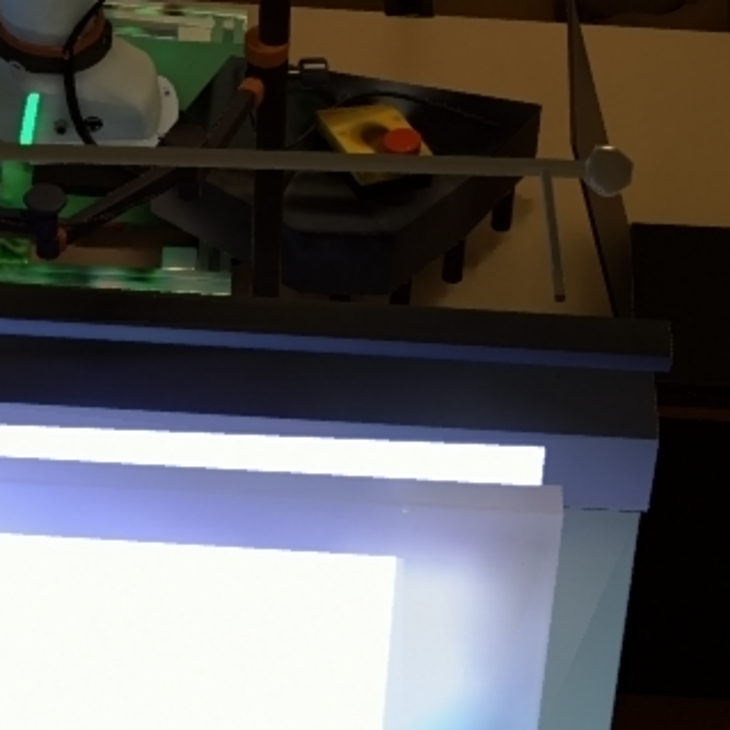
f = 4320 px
Find the distance between point (678, 497) and the camera. 5.50 meters.
What is the distance between point (678, 497) and point (483, 207), measured point to point? 0.78 meters.
How far does the camera sit from point (236, 207)? 4.75 meters.
Determine the distance from point (236, 207) to point (470, 227). 0.28 meters.
